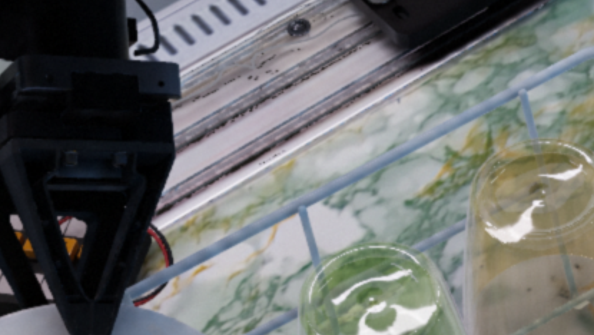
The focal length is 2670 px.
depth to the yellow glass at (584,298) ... 111.4 cm.
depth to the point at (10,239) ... 105.4 cm.
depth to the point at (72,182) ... 102.7 cm.
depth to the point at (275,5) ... 139.1 cm.
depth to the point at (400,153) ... 114.3 cm.
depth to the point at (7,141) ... 101.7 cm.
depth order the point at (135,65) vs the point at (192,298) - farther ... The point at (192,298).
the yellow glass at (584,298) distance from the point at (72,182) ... 22.9 cm.
